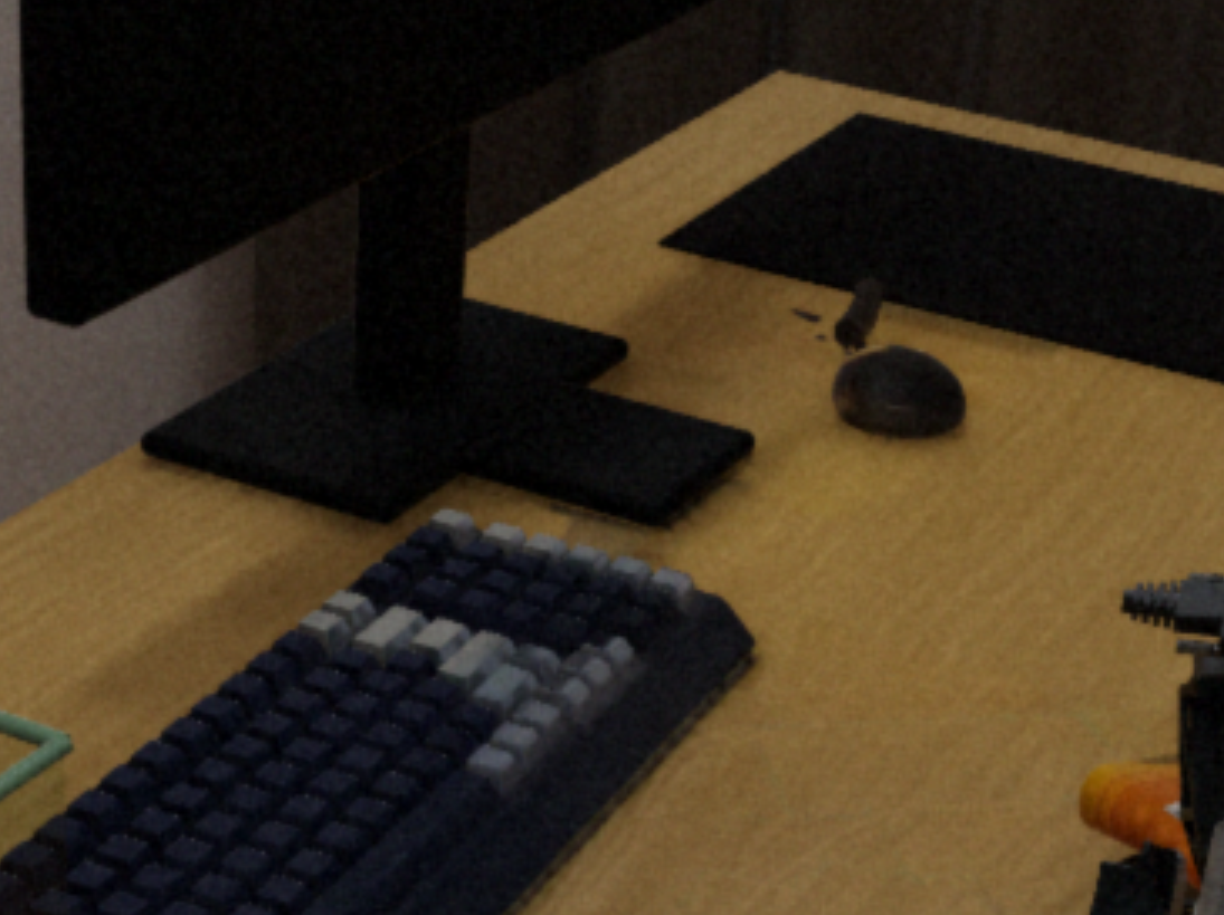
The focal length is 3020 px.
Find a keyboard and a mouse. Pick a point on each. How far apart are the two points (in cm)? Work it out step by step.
Keyboard: at (387, 799), depth ≈ 104.3 cm
Mouse: at (870, 383), depth ≈ 141.6 cm
Gap across the image ≈ 25.6 cm
Depth gap = 141.6 - 104.3 = 37.3 cm
Total distance = √(gap across the image² + depth gap²) = √(25.6² + 37.3²) = 45.2 cm
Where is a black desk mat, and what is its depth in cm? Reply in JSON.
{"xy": [1047, 222], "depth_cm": 168.9}
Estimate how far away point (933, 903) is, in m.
1.062
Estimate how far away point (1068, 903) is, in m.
1.069
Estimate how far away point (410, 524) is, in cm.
130.0
